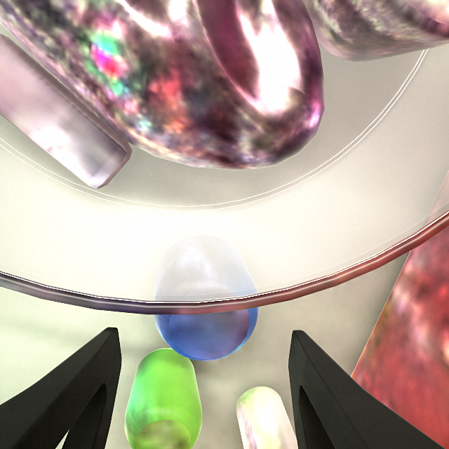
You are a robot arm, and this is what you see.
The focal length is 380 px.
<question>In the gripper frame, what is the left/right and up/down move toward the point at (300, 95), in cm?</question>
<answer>You'd move 3 centimetres right and 7 centimetres up.</answer>
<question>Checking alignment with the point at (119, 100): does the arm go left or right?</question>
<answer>Should be left.</answer>
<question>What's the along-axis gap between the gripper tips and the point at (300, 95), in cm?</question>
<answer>Still 2 centimetres.</answer>
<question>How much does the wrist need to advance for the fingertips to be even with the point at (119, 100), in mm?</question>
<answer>Still 14 millimetres.</answer>
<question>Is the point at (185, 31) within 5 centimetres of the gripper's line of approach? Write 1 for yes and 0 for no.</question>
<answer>0</answer>
